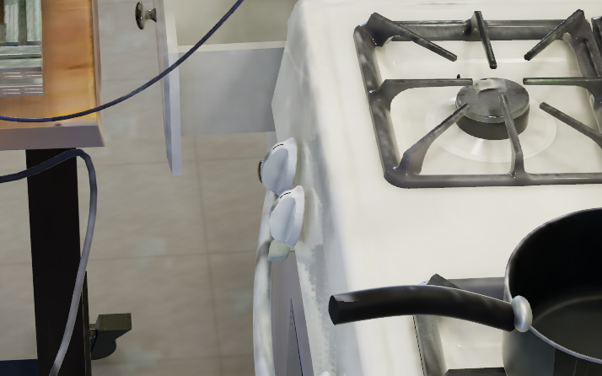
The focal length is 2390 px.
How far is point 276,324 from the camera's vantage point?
2483mm

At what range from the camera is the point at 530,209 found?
2079 millimetres

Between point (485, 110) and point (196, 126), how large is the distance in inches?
15.23

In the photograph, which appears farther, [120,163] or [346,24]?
[120,163]

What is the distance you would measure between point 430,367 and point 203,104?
63.4cm

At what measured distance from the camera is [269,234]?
2273 mm

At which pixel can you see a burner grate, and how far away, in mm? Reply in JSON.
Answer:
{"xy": [593, 75], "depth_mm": 2245}

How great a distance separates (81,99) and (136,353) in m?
0.954

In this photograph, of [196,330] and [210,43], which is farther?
[196,330]

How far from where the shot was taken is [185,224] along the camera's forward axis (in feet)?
11.587

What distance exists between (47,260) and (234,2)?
38.5cm

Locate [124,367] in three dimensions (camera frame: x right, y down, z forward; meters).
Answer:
(-0.242, 0.247, 3.276)

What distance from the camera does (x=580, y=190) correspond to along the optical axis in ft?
6.902

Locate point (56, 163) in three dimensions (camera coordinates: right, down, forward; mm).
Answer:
(-249, -25, 2429)

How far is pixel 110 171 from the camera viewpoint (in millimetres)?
3634

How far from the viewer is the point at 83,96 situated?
240.4 centimetres

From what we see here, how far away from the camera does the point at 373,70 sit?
87.85 inches
